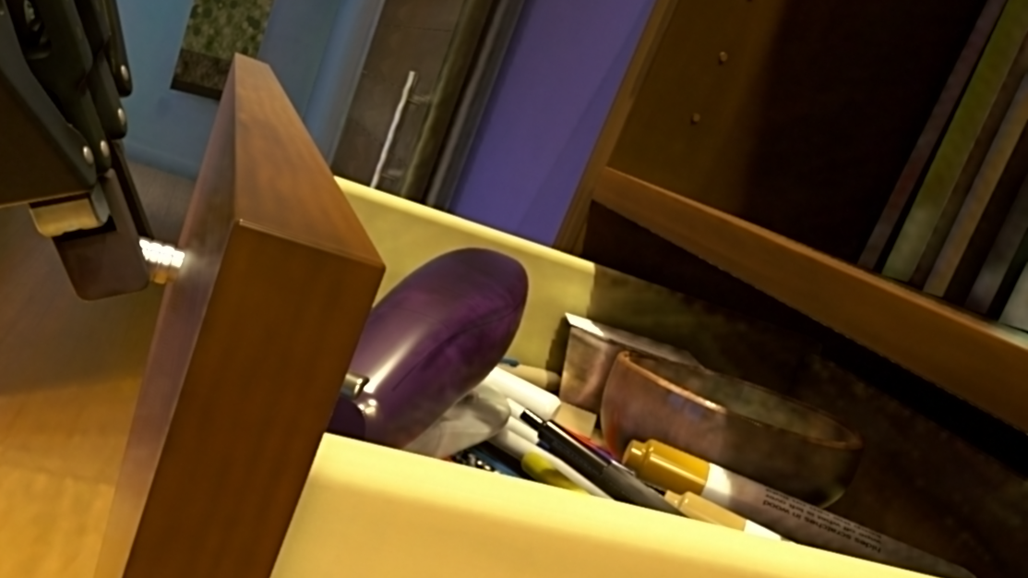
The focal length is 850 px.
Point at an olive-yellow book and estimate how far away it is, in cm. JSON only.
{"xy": [925, 229], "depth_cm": 44.6}
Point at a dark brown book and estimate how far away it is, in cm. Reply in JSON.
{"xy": [1001, 164], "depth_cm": 42.7}
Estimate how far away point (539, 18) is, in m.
1.766
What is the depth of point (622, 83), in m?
0.452
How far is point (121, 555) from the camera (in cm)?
11.2
